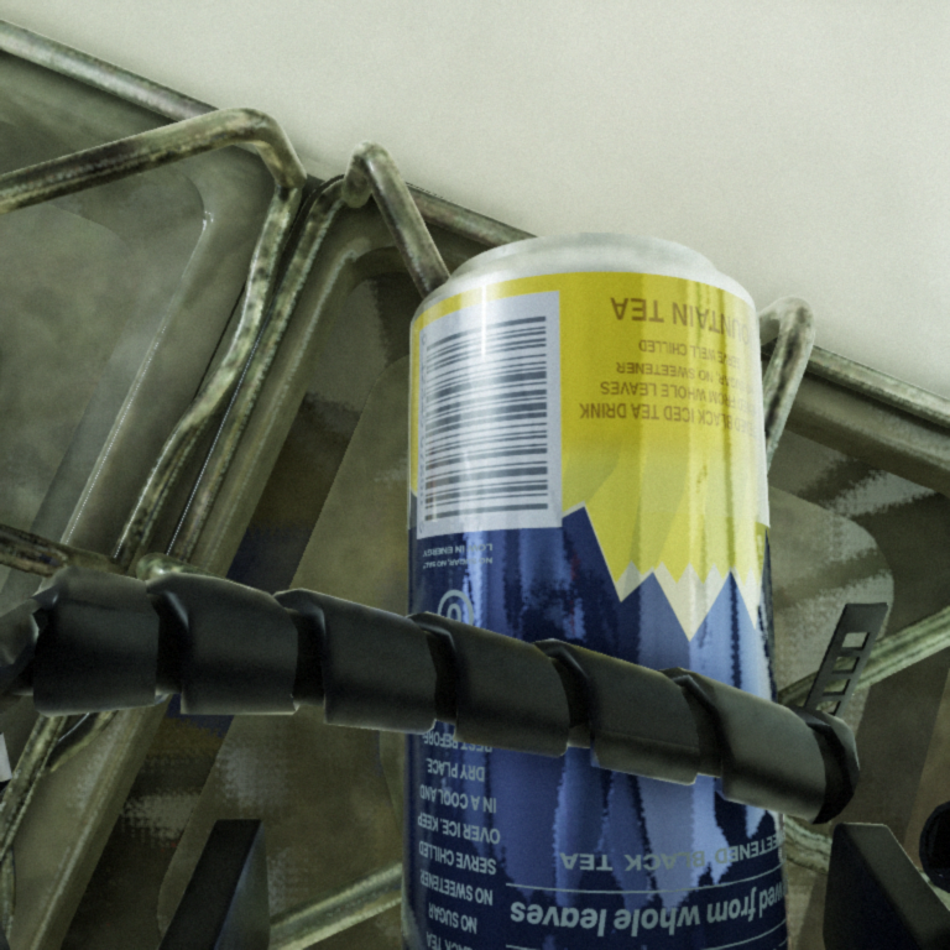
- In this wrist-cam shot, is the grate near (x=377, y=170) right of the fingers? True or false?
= False
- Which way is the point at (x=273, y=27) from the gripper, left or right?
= left
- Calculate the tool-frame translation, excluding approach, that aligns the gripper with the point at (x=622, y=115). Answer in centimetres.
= right: 2.7; up: 12.3
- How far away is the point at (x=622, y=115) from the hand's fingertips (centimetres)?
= 17.5
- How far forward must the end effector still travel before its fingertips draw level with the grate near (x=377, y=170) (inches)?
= 2.6
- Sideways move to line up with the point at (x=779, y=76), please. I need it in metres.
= right: 0.070
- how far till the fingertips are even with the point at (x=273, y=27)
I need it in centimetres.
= 11.9
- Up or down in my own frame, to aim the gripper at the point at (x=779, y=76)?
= up
